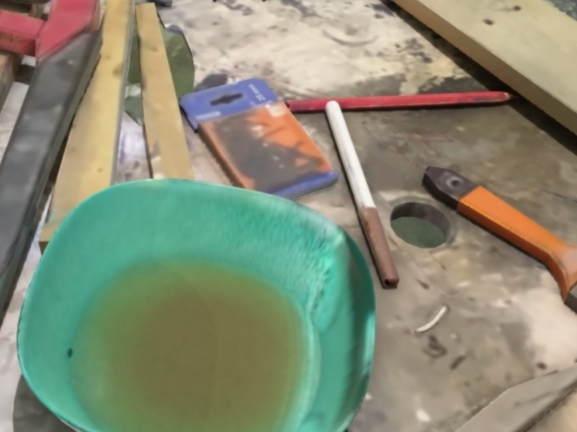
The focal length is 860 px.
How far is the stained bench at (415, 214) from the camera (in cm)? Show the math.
True size: about 3.8 cm
Edges: (394, 207), (450, 228)
Size in pixels = sqrt((450 - 394)^2 + (228 - 207)^2) = 60 px
Distance = focal length * true size / size in pixels = 860 * 3.8 / 60 = 54.5 cm
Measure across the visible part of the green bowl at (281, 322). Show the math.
True size: about 17.3 cm
Edges: (26, 292), (372, 361)
Size in pixels = sqrt((372 - 26)^2 + (361 - 292)^2) = 353 px
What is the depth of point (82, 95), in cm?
58.0
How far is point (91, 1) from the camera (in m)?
0.607
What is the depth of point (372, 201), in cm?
54.6
